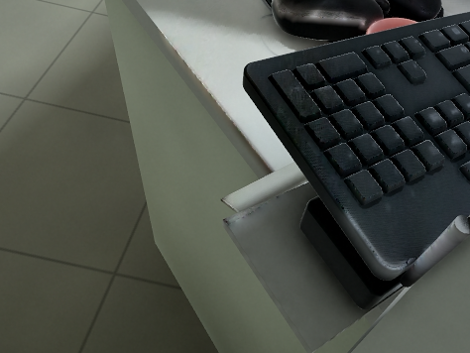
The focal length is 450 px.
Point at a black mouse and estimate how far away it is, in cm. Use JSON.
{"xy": [334, 17], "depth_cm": 40.1}
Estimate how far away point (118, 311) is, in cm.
97.9
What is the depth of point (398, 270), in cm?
21.7
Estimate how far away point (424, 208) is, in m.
0.24
